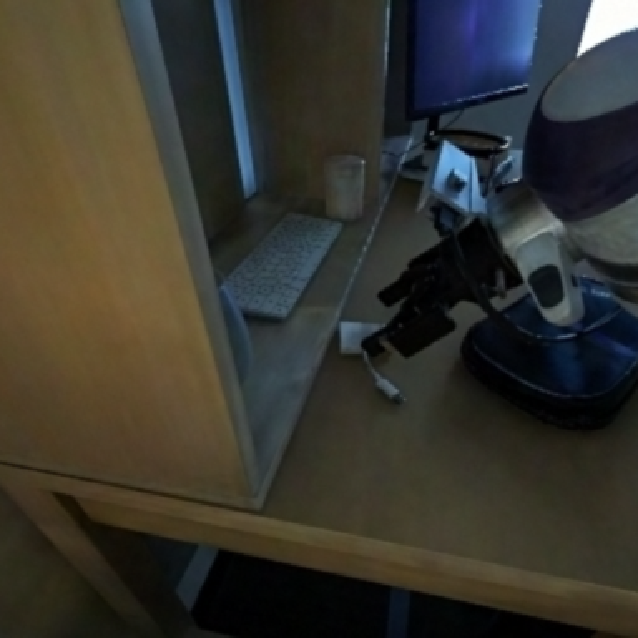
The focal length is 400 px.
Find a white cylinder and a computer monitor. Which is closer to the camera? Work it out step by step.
White cylinder: at (346, 186), depth ≈ 65.5 cm
Computer monitor: at (447, 72), depth ≈ 74.7 cm
Compare the depths: 65.5 < 74.7
Closer to the camera: white cylinder
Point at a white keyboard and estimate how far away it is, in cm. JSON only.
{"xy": [296, 240], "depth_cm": 60.9}
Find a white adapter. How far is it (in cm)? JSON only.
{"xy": [349, 343], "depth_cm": 44.8}
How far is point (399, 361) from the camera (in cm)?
44.3
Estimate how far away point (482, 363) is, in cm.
40.4
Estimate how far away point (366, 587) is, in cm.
94.9
